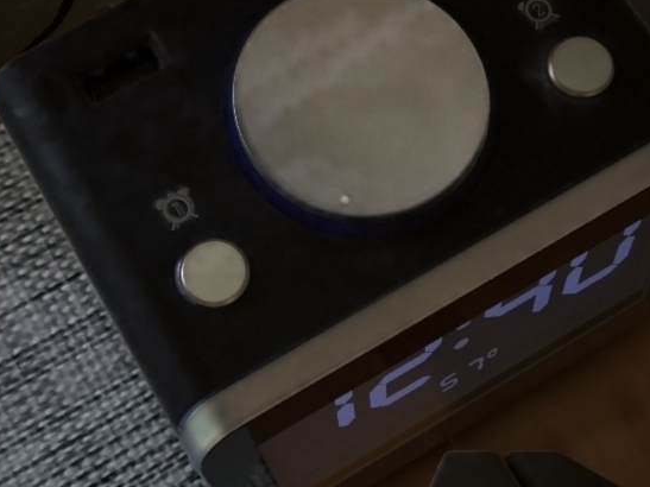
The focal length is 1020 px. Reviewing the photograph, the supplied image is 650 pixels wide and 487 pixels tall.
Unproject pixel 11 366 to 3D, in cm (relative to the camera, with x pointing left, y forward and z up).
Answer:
(6.4, 20.7, -2.5)

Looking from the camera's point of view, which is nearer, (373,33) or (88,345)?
(373,33)

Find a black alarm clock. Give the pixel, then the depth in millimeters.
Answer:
[378, 130], 153 millimeters

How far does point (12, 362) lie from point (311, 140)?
0.092 m

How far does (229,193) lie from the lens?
0.153m

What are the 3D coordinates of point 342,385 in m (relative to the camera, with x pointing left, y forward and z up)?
(-0.003, 0.151, -0.021)

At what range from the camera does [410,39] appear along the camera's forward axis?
6.22 inches

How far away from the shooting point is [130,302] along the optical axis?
0.490ft

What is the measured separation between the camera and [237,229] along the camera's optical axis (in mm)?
152

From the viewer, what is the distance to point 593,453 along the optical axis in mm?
207

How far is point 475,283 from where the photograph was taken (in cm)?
15.0

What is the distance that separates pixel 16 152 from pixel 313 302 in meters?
0.100

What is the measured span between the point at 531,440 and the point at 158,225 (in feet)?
0.317

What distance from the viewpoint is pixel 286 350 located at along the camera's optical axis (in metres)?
0.146

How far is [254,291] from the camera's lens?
0.149 metres

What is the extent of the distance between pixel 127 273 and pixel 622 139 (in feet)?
0.253

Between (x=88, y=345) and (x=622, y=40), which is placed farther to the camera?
(x=88, y=345)

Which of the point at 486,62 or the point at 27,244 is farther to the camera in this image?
the point at 27,244
